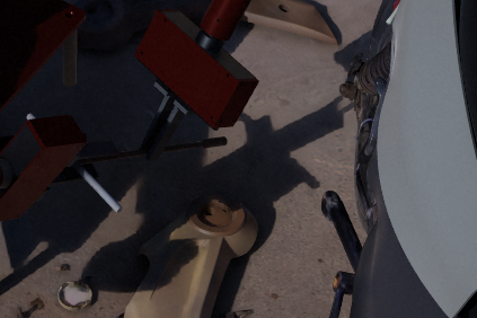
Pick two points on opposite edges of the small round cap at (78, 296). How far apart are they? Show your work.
Physical size ≈ 4.8 cm
Edges: (57, 296), (92, 296)
Apparent size = 92 − 57 = 35 px
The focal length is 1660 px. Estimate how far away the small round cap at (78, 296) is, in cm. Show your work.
Distance = focal length × physical size ÷ apparent size = 1660 × 4.8 ÷ 35 = 227.7 cm
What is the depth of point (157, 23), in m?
2.175
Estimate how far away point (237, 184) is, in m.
2.453
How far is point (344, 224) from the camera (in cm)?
216.5
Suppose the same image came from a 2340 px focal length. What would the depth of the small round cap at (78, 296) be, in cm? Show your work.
Distance = focal length × physical size ÷ apparent size = 2340 × 4.8 ÷ 35 = 320.9 cm
